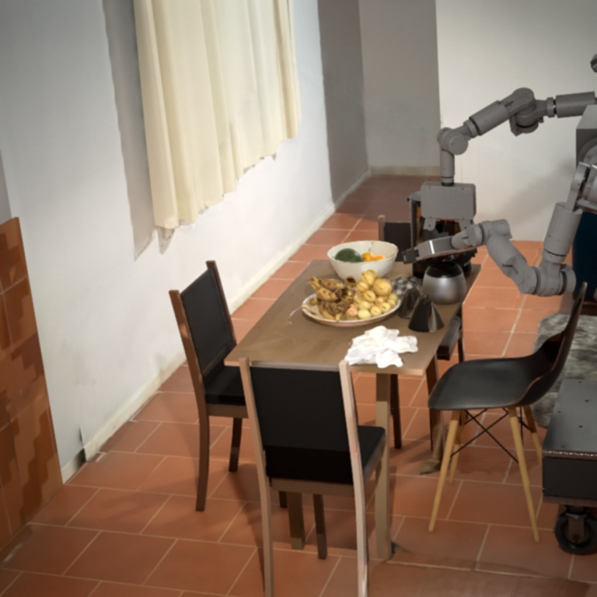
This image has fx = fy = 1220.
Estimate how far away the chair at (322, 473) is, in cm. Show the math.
True size ≈ 35.4 cm
Edges: (258, 481), (375, 468)
Apparent size = √((375 - 258)² + (481 - 468)²) = 118 px
Distance = focal length × true size / apparent size = 1220 × 35.4 / 118 = 366.0 cm
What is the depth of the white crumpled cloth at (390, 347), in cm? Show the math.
True size ≈ 20.7 cm
Edges: (352, 344), (417, 350)
Apparent size = √((417 - 352)² + (350 - 344)²) = 65 px
Distance = focal length × true size / apparent size = 1220 × 20.7 / 65 = 388.5 cm
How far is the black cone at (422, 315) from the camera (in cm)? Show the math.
True size ≈ 10.7 cm
Edges: (408, 325), (436, 308)
Apparent size = √((436 - 408)² + (325 - 308)²) = 33 px
Distance = focal length × true size / apparent size = 1220 × 10.7 / 33 = 395.6 cm
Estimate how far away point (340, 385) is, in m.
3.394
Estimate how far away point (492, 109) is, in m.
3.869
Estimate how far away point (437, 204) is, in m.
4.010
